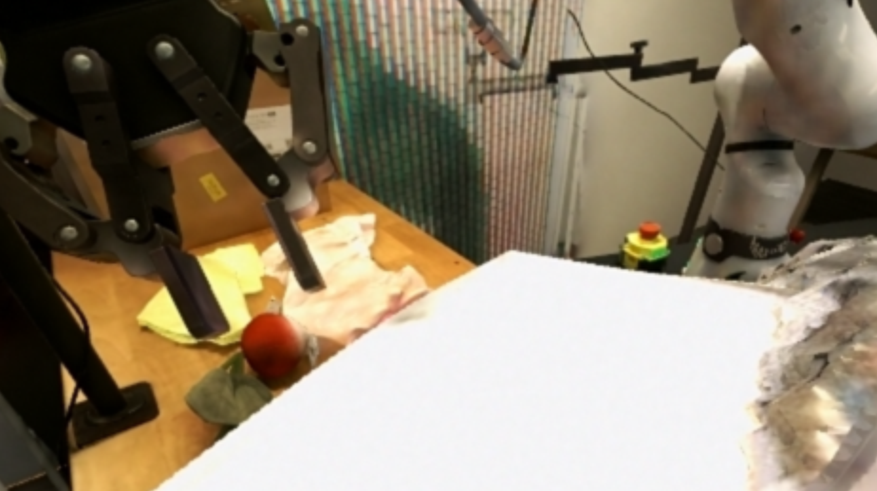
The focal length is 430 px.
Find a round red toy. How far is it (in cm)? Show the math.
Pixel: (268, 349)
Opposite edges: (204, 420), (298, 326)
Size in the image = sqrt((298 - 204)**2 + (420 - 326)**2) = 133 px
Physical size ~ 14.6 cm
Distance = focal length * physical size / size in the image = 430 * 14.6 / 133 = 47.2 cm
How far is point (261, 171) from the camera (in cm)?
17.0
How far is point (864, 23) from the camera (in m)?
0.483
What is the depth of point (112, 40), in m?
0.161
